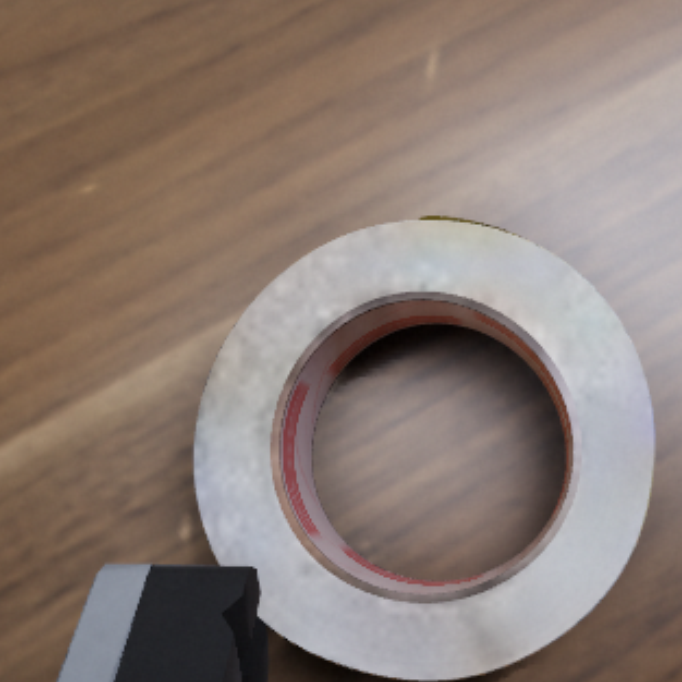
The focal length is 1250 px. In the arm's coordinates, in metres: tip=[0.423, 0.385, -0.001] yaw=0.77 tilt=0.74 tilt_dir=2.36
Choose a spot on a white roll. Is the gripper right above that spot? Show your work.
White roll: at (382, 277)
Going straight down, the gripper lands at: (535, 570)
Gap right in the image ≈ -0.023 m
Gap up in the image ≈ 0.041 m
Image right, in the arm's axes = (cos(yaw), sin(yaw)) = (cos(0.77), sin(0.77)) = (0.718, 0.696)
Image up, in the arm's axes = (-sin(yaw), cos(yaw)) = (-0.696, 0.718)
Move = gap right * image right + gap up * image up = -0.023 * (0.718, 0.696) + 0.041 * (-0.696, 0.718) = (-0.045, 0.013) m
Goal = tip + move = (0.423, 0.385) + (-0.045, 0.013) = (0.378, 0.398) m
Distance to move = sqrt((-0.045)^2 + 0.013^2) = 0.047 m
Lined up (within 0.02 m)? 0.047 >= 0.02, so no
